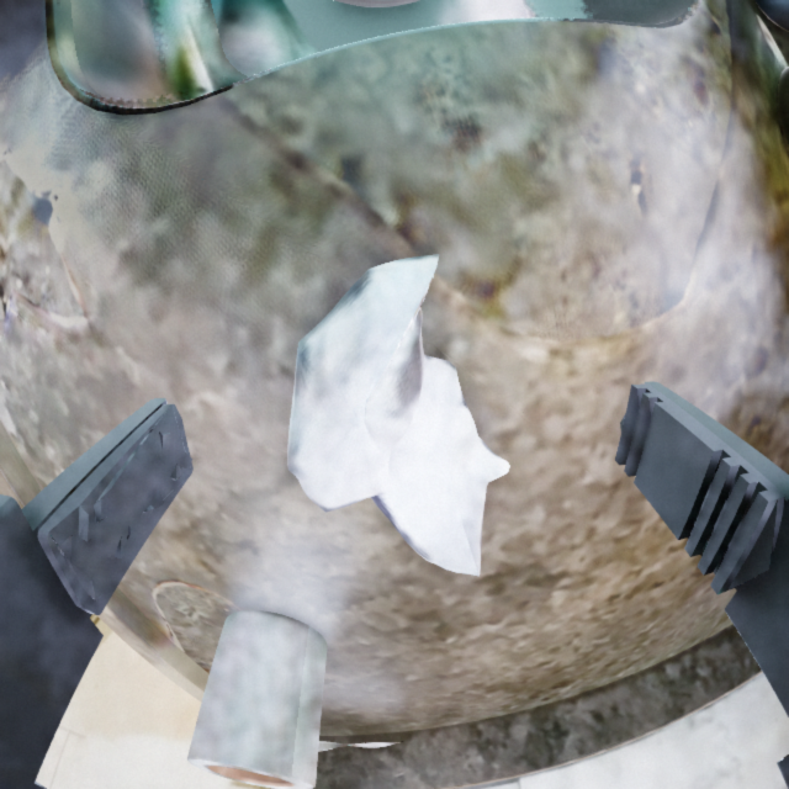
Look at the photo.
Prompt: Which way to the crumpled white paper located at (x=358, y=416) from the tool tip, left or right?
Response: Left.

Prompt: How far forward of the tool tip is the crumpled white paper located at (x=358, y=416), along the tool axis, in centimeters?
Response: 4.1 centimeters.

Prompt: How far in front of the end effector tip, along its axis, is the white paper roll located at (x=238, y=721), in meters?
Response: 0.007 meters.

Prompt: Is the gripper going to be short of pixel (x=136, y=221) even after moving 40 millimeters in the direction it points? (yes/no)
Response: Yes.

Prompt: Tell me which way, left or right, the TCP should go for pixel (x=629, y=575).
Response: Right.

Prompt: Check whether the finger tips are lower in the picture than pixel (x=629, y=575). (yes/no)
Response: No.

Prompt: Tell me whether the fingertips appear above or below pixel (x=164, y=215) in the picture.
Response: Below.

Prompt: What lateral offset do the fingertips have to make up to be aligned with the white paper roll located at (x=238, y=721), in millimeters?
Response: Left by 79 millimeters.

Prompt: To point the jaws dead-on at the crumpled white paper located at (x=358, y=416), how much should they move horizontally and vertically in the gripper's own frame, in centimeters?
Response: Left by 1.2 centimeters, down by 1.7 centimeters.

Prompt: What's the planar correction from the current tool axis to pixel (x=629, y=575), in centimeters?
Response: Right by 14.7 centimeters, down by 15.4 centimeters.

